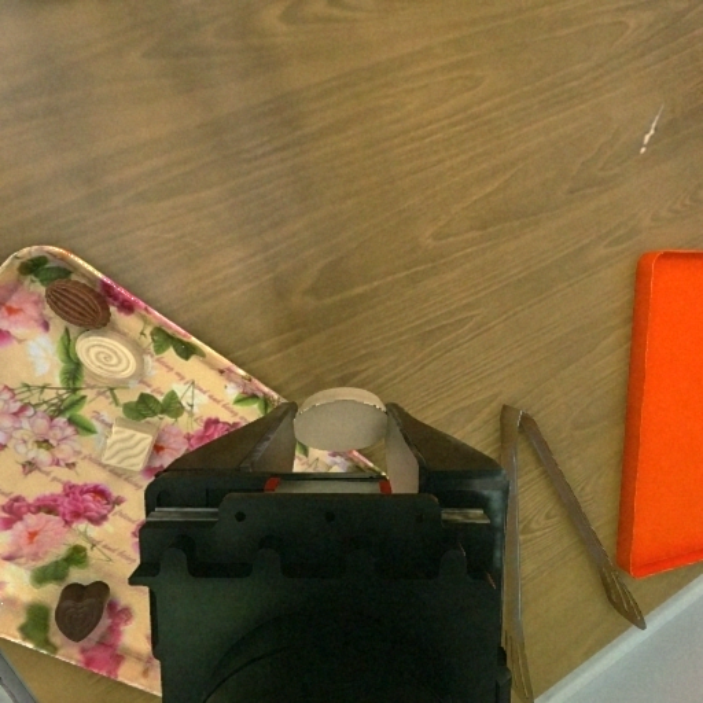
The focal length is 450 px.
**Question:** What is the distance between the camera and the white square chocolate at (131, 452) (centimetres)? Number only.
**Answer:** 28.1

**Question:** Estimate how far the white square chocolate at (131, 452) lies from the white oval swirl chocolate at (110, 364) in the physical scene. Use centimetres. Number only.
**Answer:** 5.6

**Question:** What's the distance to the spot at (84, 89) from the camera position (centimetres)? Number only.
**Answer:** 26.8

